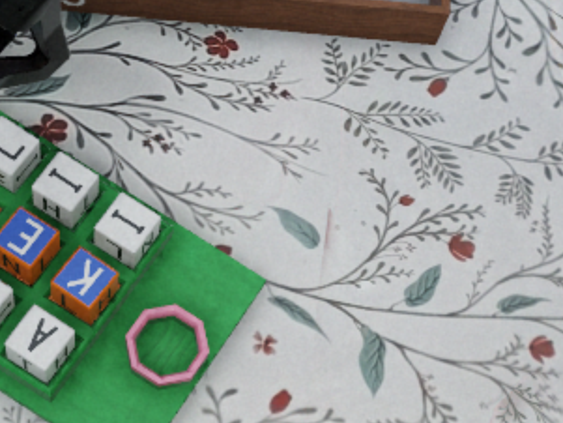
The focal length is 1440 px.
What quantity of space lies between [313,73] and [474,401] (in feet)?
0.551

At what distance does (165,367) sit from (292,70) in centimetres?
15.6

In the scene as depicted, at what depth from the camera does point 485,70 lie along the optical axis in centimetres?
67.7

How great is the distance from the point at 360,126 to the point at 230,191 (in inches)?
2.71

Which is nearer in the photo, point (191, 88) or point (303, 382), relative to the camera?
point (303, 382)

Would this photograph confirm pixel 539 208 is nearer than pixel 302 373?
No

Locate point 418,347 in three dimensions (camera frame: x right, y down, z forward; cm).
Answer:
(5.9, 5.9, 62.0)

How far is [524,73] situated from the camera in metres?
0.679

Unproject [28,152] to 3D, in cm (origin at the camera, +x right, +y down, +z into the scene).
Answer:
(-10.3, -2.4, 59.4)

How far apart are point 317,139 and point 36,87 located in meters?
0.127

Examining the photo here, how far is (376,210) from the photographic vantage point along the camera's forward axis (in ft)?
2.106

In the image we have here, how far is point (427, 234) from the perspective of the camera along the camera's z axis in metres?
0.641

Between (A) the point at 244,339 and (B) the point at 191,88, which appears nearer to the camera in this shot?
(A) the point at 244,339

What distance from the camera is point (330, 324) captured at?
0.619 m

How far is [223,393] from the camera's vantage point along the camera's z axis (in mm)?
602

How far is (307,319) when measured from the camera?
2.029 feet

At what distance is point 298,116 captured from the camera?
65.4 cm

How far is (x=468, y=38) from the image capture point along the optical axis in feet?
2.237

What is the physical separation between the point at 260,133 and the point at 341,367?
0.113m

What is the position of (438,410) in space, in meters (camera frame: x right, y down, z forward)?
(0.067, 0.085, 0.611)

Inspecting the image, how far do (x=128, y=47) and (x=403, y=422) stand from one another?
209 mm
